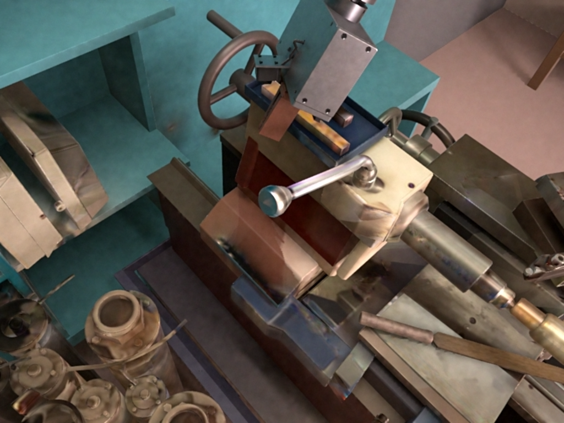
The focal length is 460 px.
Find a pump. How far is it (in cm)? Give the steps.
Pixel: (137, 331)
Endpoints: (104, 294), (138, 353)
Span in the image = √((138 - 104)² + (353 - 294)²) = 68 px
Actual span ≈ 12.3 cm
Distance from the camera = focal length × actual span / span in the image = 460 × 12.3 / 68 = 83.2 cm
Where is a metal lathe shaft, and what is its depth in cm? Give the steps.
Pixel: (546, 336)
Endpoints: (533, 340), (554, 315)
Span in the image = √((554 - 533)² + (340 - 315)²) = 33 px
Actual span ≈ 3.7 cm
Distance from the camera = focal length × actual span / span in the image = 460 × 3.7 / 33 = 51.6 cm
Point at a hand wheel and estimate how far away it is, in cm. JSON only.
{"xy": [448, 140], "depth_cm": 94.2}
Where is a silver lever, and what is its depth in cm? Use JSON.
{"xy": [365, 166], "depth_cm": 52.4}
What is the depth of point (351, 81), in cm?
43.0
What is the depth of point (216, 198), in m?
0.88
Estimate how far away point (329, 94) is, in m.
0.44
